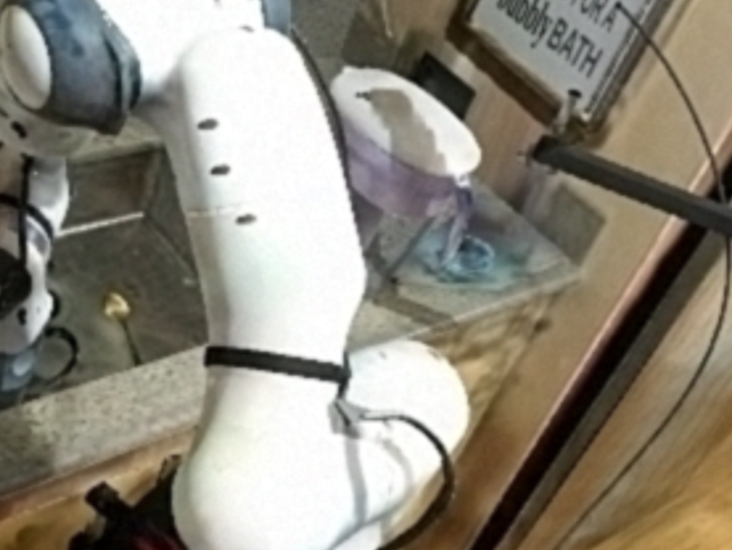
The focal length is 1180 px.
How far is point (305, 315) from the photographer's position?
750 millimetres

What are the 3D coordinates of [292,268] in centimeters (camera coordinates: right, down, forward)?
(-4.7, -0.4, 74.4)

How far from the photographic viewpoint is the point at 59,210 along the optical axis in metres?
1.150

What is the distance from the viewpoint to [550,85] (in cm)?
175.0

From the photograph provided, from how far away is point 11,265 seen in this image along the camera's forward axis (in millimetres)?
1076

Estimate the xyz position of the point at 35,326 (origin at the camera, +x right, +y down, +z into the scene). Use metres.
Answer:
(-0.334, 0.052, 1.165)

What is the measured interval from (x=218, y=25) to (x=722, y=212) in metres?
0.574

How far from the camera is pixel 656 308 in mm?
1798

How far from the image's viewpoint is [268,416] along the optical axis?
74.0cm

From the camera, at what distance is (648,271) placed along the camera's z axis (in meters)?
1.776

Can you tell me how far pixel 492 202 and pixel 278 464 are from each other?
3.815 feet

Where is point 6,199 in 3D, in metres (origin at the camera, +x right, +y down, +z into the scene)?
(-0.342, -0.072, 1.096)

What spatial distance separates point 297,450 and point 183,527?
89mm

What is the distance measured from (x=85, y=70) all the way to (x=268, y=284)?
0.178 m

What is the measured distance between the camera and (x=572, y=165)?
45.02 inches

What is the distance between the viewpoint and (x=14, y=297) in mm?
1094
